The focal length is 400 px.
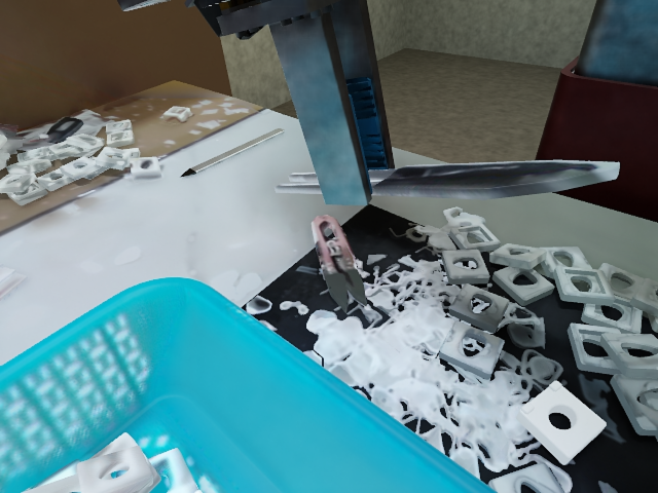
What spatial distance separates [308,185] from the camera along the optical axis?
0.209 metres

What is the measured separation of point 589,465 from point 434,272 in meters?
0.140

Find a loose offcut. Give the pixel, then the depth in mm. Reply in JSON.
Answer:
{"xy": [260, 307], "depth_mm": 279}

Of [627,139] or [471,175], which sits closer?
[471,175]

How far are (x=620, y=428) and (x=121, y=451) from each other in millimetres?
245

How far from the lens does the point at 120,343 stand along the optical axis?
0.209 metres

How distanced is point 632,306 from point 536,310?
2.24 inches

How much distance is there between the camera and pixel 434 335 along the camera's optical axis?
0.251 m

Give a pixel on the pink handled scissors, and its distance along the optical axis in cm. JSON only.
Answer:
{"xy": [348, 273], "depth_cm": 29.4}

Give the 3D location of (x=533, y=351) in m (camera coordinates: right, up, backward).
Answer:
(0.121, -0.062, -0.239)

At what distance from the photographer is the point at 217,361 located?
0.209m

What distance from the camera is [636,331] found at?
0.239 meters

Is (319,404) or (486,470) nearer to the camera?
(319,404)

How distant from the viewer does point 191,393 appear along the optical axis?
0.760ft

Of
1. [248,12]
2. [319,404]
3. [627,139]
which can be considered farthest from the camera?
[627,139]

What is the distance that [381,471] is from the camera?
0.152 m

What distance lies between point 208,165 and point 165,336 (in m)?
0.262

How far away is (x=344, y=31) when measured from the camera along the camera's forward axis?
17.2cm

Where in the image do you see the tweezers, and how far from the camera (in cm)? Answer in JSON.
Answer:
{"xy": [413, 179], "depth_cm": 18.1}

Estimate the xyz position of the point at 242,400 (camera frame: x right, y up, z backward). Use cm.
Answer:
(-4.3, -7.7, -20.1)
